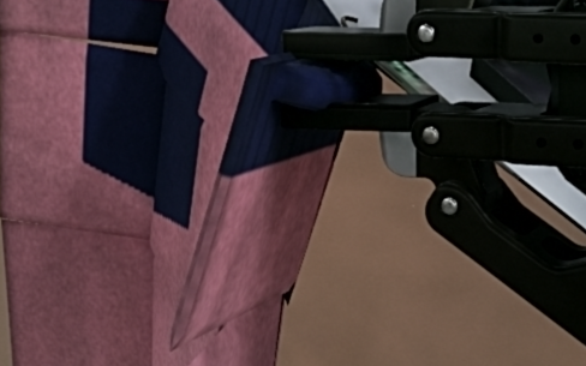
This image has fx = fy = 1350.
Please compare the jogging trousers near column 196, row 279 and pixel column 42, row 234 and say which is nearer to the camera.
the jogging trousers near column 196, row 279
i need the depth for pixel column 560, row 263
A rough figure will do.
about 33 centimetres
What is the depth value of pixel column 240, row 71? A rough figure will do.
about 49 centimetres
Find the real distance, not the image one, between pixel column 507, row 53 and the jogging trousers near column 196, row 279. A rough figure will do.
about 10 centimetres
the depth at pixel column 446, row 87? A rough figure will do.
about 153 centimetres
Relative to the camera, is pixel column 434, row 299 farther off than pixel column 507, row 53?
yes
